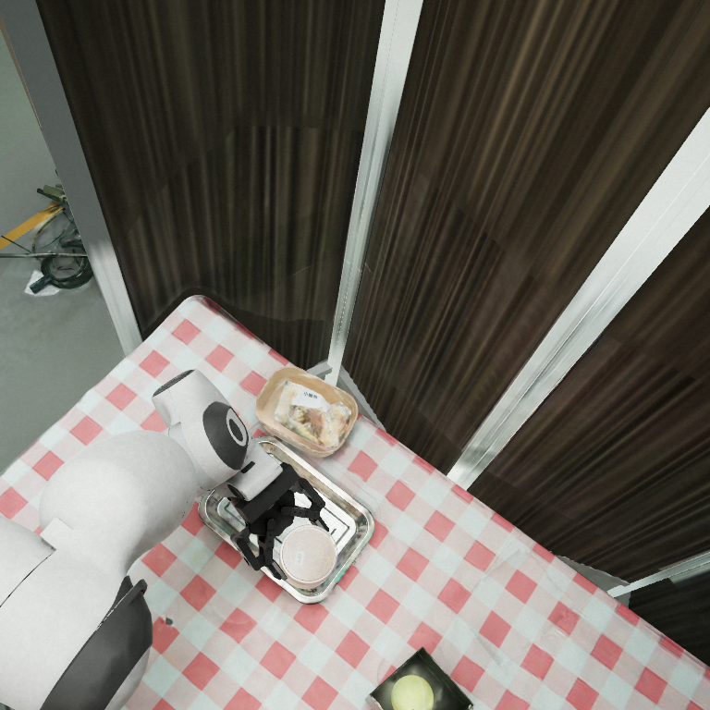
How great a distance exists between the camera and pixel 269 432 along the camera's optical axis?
4.236ft

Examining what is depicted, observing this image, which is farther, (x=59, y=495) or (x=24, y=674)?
(x=59, y=495)

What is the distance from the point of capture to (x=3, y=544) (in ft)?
1.836

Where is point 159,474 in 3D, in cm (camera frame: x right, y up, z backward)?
(-16.8, -10.3, -64.7)

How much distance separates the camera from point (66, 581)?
560mm

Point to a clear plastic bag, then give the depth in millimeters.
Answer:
(305, 415), 1253 millimeters

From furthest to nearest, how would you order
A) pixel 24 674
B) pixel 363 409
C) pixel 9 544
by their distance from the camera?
pixel 363 409 → pixel 9 544 → pixel 24 674

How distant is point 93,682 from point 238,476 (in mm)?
482

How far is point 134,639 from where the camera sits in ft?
1.839

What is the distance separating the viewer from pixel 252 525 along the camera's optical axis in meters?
1.074

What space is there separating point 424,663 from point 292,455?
386 mm

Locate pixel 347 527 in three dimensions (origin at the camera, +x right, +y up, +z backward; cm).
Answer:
(-1.3, -28.2, -123.3)

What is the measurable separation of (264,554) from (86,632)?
0.552m

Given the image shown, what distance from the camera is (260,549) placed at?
1102 millimetres

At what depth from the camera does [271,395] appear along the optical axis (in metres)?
1.317

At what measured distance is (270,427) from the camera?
1.242 m

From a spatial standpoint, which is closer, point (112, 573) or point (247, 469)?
point (112, 573)

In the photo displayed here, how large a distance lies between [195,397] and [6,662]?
475 millimetres
